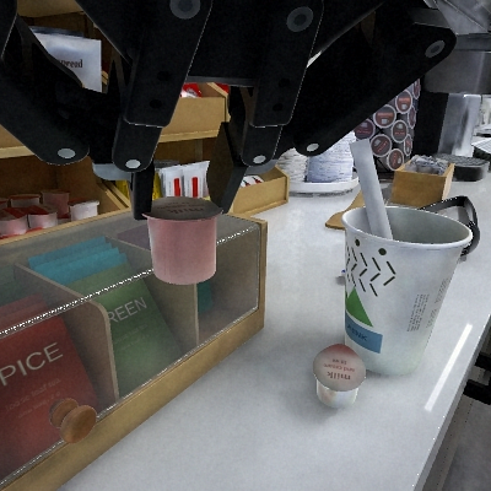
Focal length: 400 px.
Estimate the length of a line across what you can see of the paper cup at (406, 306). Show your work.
Actual size ≈ 12.7 cm
Endpoints: (406, 207), (406, 372)
Size in the image = 372 − 207 = 165 px
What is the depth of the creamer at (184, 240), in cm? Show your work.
Actual size ≈ 2.7 cm
Endpoints: (149, 236), (215, 244)
Size in the image = √((215 − 149)² + (244 − 236)²) = 66 px
Distance from the camera = focal length × actual size ÷ size in the image = 400 × 2.7 ÷ 66 = 16.4 cm
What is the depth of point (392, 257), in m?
0.26
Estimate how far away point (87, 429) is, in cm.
19.6
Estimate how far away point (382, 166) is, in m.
0.94
